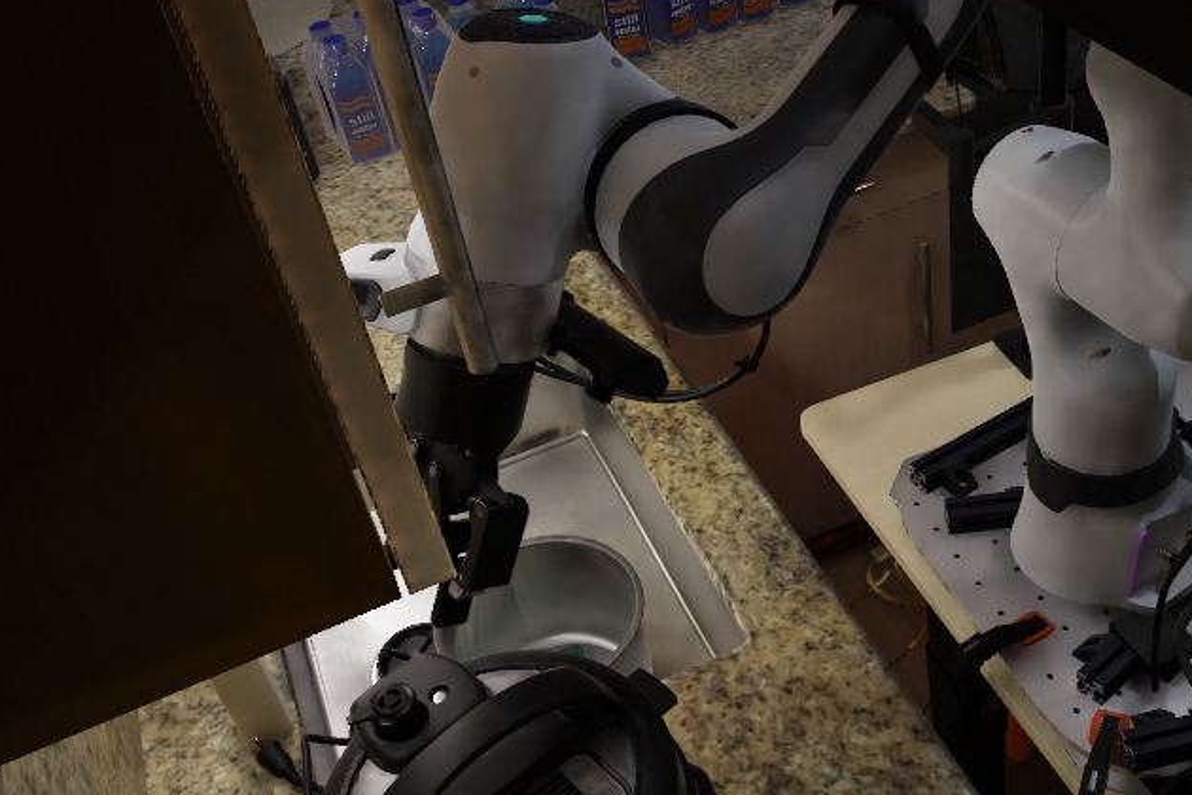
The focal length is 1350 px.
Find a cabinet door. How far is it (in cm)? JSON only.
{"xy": [220, 10], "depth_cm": 33.1}
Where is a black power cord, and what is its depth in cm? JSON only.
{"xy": [282, 769], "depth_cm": 111.6}
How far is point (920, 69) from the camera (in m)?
0.686
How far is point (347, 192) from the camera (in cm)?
188.3
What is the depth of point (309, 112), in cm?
198.5
